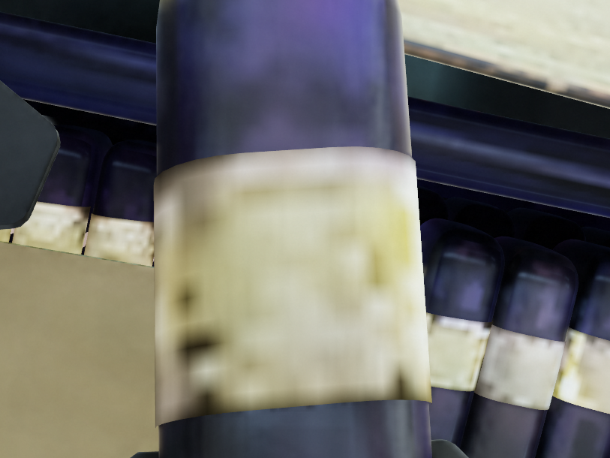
Under 100 centimeters from the camera, the surface at x=68, y=132? True or false?
Answer: true
What distance is the surface at x=315, y=205 from the camera at? Roughly is fine. Reply in plain English.
Answer: It's roughly 10 centimeters from the lens.
Which lies at a shorter distance from the camera: the surface at x=264, y=302 or the surface at x=578, y=281? Reply in plain English.
Answer: The surface at x=264, y=302 is in front.
What's the as-the-crow-flies distance from the surface at x=175, y=417 to the surface at x=68, y=132? Roughly is fine. Reply in plain English.
Answer: They're about 34 centimeters apart.
Please tell me the depth of the surface at x=597, y=414 as seen from the camera. Roughly is fine. Reply in plain English.
Answer: That's 37 centimeters.
